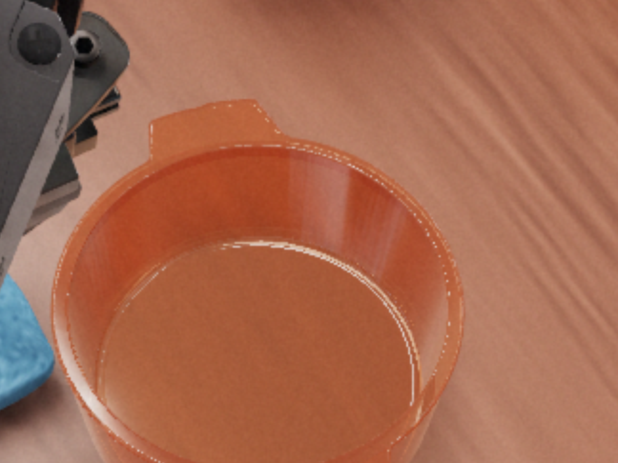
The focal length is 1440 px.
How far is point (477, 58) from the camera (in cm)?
39.8
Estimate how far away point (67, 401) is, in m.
0.330
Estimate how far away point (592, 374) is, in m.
0.351
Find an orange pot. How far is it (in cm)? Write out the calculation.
Pixel: (229, 342)
Opposite edges: (72, 231), (426, 429)
Size in the image = sqrt((426 - 72)**2 + (429 - 231)**2) = 406 px
True size ~ 8.8 cm
Distance = focal length * true size / size in the image = 1440 * 8.8 / 406 = 31.2 cm
